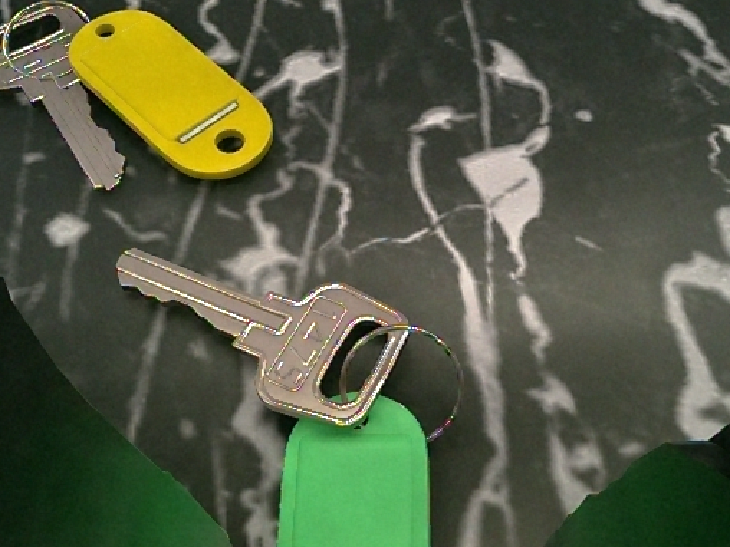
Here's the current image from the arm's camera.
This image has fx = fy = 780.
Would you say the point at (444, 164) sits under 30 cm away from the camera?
Yep
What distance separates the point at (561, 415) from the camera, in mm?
Roughly 120 mm from the viewpoint.
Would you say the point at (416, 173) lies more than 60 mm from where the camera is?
Yep
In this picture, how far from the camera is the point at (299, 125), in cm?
Looks like 15.2 cm.
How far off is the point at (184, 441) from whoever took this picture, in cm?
The point at (184, 441) sits about 12.1 cm away.
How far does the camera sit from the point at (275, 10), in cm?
About 16.9 cm from the camera.
